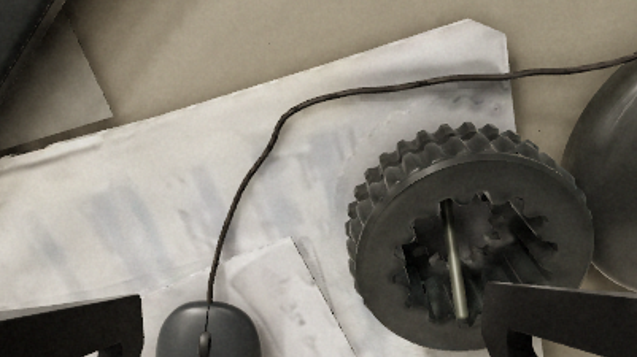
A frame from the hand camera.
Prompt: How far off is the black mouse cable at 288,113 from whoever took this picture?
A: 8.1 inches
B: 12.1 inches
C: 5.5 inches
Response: A: 8.1 inches

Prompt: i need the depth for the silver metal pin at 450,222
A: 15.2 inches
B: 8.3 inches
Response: B: 8.3 inches

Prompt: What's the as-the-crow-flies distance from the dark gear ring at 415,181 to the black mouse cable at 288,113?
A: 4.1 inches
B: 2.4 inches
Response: B: 2.4 inches

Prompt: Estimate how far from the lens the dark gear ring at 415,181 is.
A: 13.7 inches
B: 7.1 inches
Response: B: 7.1 inches

